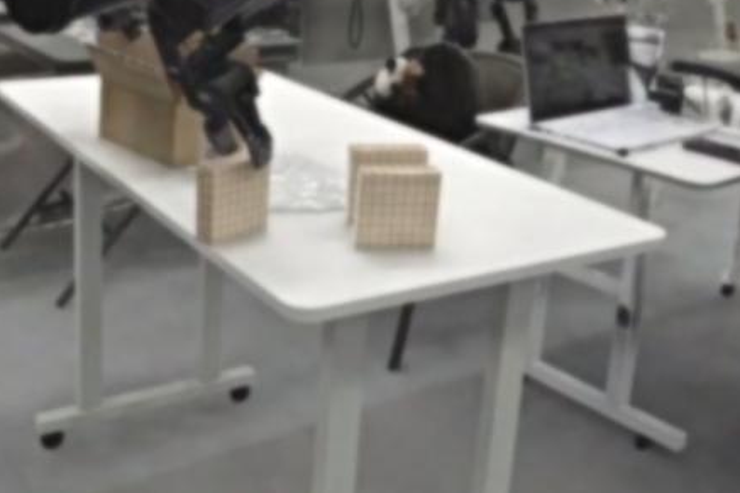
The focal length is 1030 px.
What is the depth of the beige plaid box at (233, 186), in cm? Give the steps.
True size ≈ 10.8 cm
Edges: (233, 154), (233, 240)
Size in pixels = 240 − 154 = 86 px
Distance from the camera = focal length × true size / size in pixels = 1030 × 10.8 / 86 = 129.3 cm
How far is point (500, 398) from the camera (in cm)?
149.8
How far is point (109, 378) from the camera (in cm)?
255.4
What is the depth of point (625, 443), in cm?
235.2
